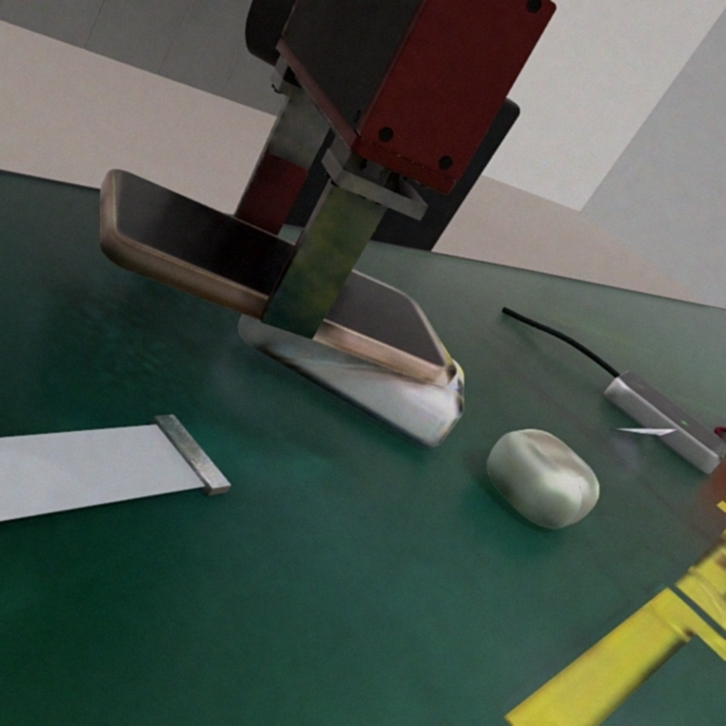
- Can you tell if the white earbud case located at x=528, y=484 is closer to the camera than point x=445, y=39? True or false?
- False.
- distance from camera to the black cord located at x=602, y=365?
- 71.5 centimetres.
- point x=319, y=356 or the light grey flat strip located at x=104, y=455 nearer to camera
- The light grey flat strip located at x=104, y=455.
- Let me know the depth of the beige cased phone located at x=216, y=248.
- 37.6 centimetres.
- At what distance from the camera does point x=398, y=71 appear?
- 28.2 centimetres.
